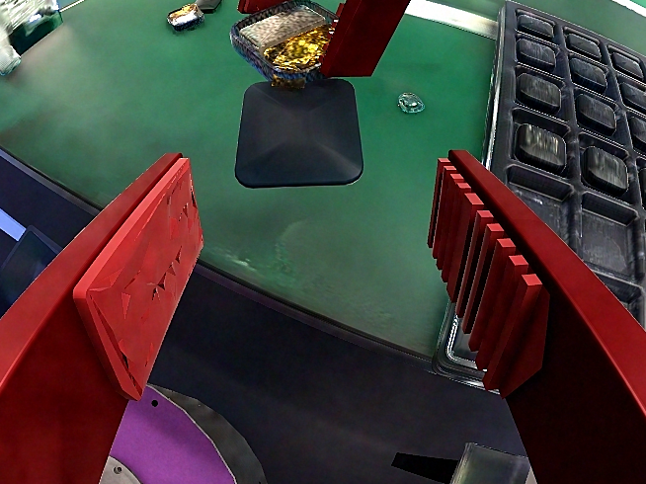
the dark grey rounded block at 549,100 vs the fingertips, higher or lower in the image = higher
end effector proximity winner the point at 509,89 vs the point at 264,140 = the point at 264,140
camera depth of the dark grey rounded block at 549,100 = 29 cm
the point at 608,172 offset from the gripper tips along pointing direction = 16 cm
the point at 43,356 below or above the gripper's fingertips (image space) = below
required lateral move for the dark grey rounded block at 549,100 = right
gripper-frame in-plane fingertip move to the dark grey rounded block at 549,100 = 20 cm right; 2 cm down
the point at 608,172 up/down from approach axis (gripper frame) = 6 cm down
